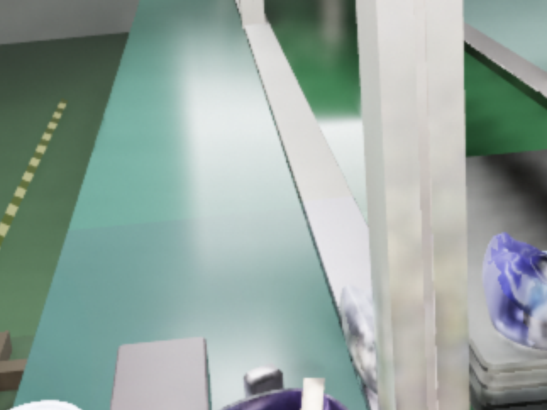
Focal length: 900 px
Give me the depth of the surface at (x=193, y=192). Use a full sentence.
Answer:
The scene depth at the surface at (x=193, y=192) is 139.9 cm.
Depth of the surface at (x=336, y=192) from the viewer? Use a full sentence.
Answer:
The surface at (x=336, y=192) lies at roughly 133.3 cm from the camera.
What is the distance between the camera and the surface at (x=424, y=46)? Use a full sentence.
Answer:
The z-distance from the camera to the surface at (x=424, y=46) is 61.2 cm.
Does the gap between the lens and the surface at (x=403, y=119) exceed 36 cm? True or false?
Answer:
true
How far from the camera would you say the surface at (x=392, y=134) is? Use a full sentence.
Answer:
The range from the camera to the surface at (x=392, y=134) is 62.9 cm.
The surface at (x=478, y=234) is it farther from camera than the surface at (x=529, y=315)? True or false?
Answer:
true
